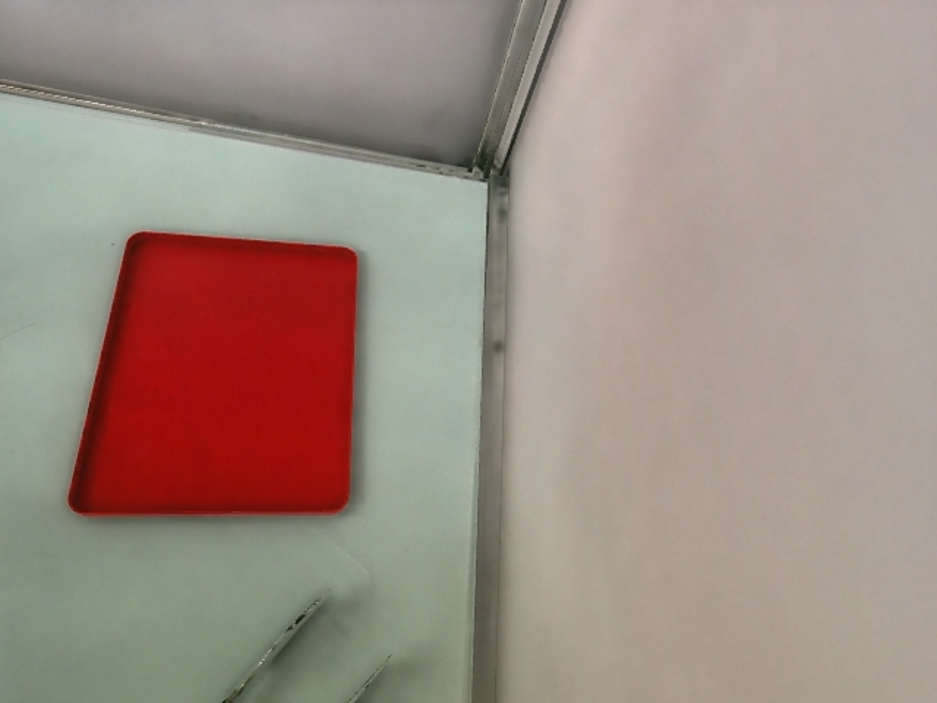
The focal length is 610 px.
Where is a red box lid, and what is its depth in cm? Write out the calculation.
Pixel: (208, 374)
Edge pixels: (96, 373), (352, 382)
Size in the image = sqrt((352 - 96)^2 + (382 - 373)^2) = 256 px
True size: about 20.4 cm
Distance from the camera = focal length * true size / size in the image = 610 * 20.4 / 256 = 48.6 cm
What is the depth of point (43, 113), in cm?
59.4
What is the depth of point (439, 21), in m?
0.570
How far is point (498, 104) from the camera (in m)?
0.621
